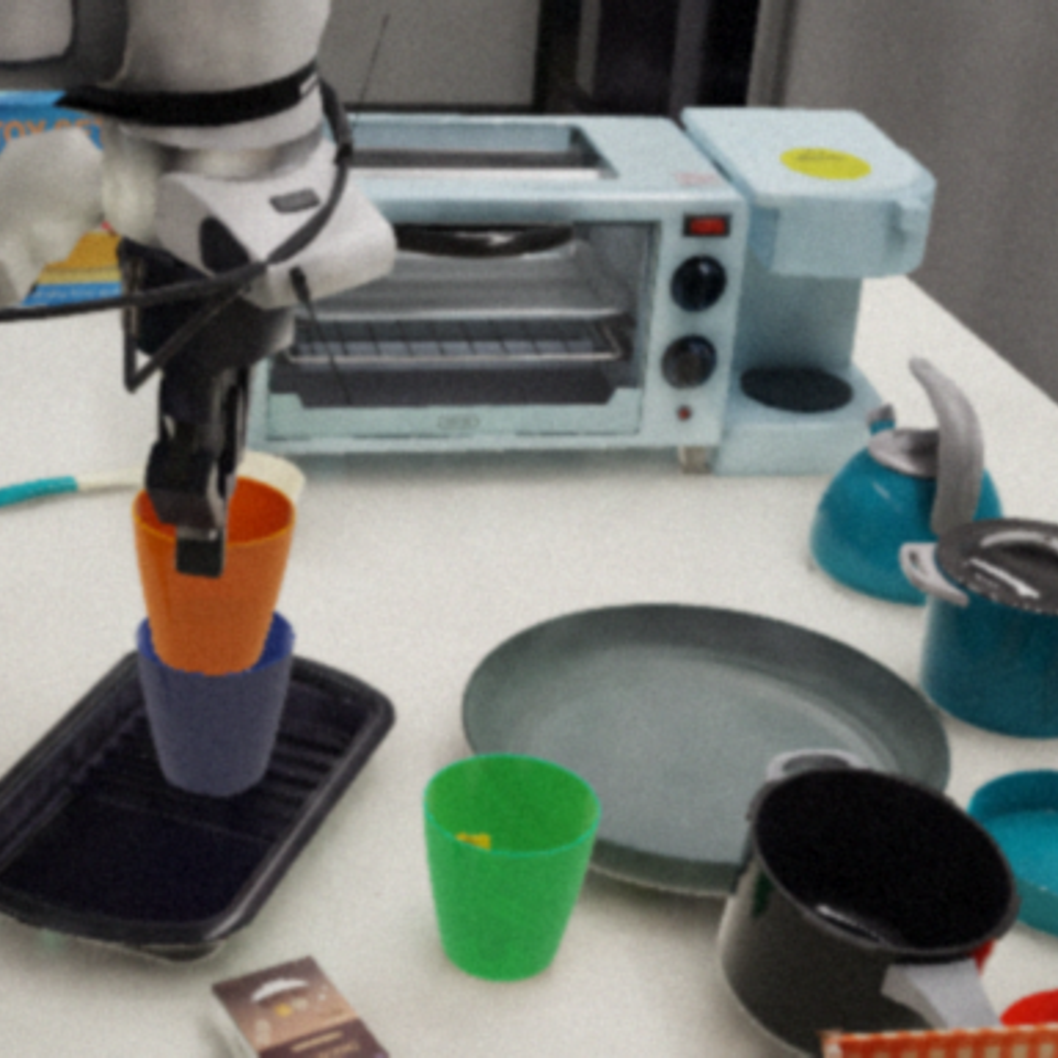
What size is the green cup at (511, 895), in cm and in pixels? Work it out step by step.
Physical size ~ 10.0 cm
Edges: (511, 754), (511, 980)
Size in the image = 980 - 754 = 226 px
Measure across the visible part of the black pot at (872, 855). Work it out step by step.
Physical size ~ 11.4 cm
Edges: (730, 889), (1007, 932)
Size in the image = sqrt((1007 - 730)**2 + (932 - 889)**2) = 280 px
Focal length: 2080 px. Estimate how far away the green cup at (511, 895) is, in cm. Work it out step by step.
Depth = focal length * physical size / size in the image = 2080 * 10.0 / 226 = 92.0 cm
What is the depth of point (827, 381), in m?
1.463
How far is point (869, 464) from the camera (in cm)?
127.2
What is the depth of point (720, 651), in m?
1.169
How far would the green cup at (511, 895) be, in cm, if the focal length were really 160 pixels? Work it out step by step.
Depth = focal length * physical size / size in the image = 160 * 10.0 / 226 = 7.1 cm
